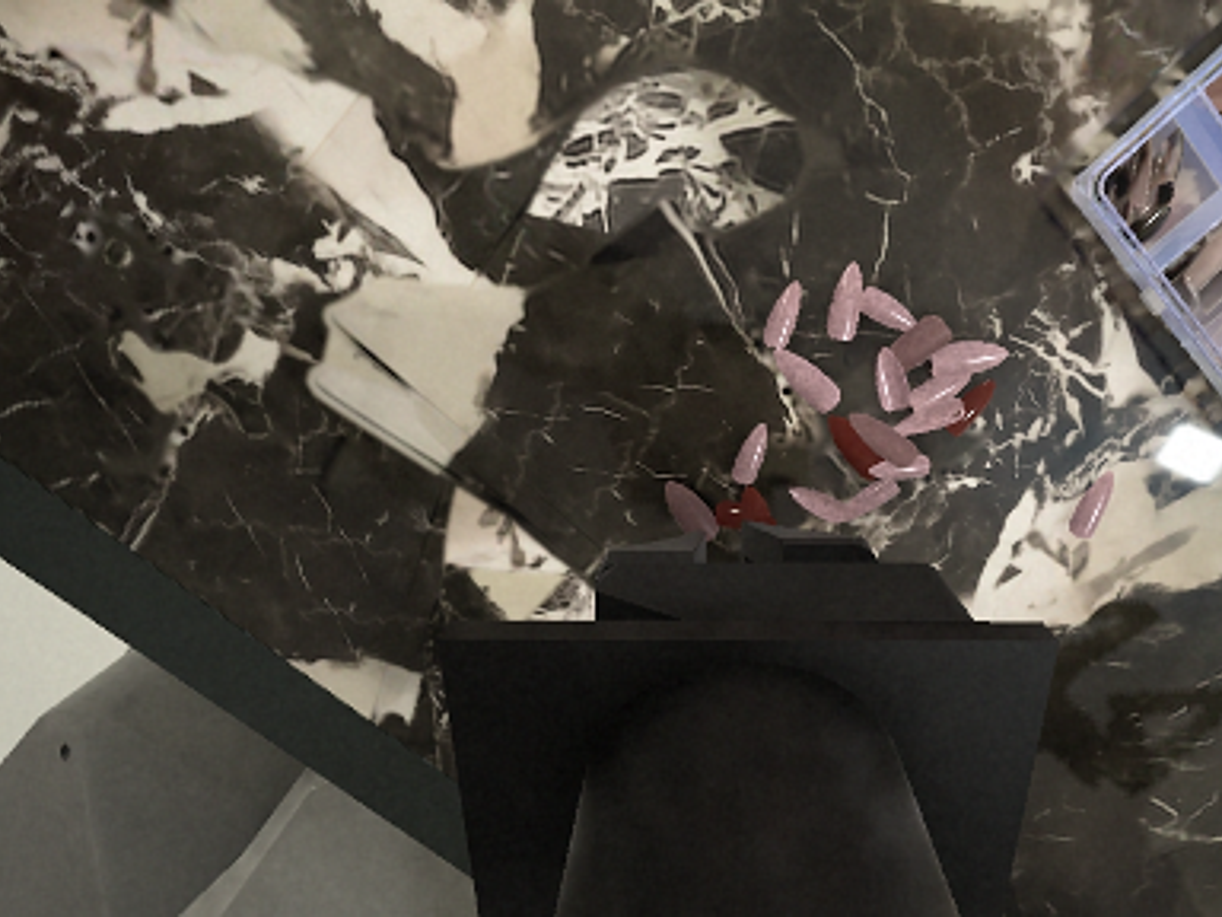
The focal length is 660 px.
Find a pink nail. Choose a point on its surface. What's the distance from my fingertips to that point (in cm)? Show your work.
Where the fingertips would meet: at (722, 544), depth ≈ 21.5 cm
Pink nail: at (819, 396), depth ≈ 21.4 cm
Ahead = object depth - fingertip depth = 21.4 - 21.5 = -0.1 cm
Right of the fingertips ≈ 3.1 cm
Down from the fingertips ≈ -4.8 cm
Distance = √(ahead² + right² + down²) = √((-0.1)² + 3.1² + (-4.8)²) = 5.7 cm
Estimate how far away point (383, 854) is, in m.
0.353
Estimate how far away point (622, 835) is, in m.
0.085
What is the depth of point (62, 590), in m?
0.241
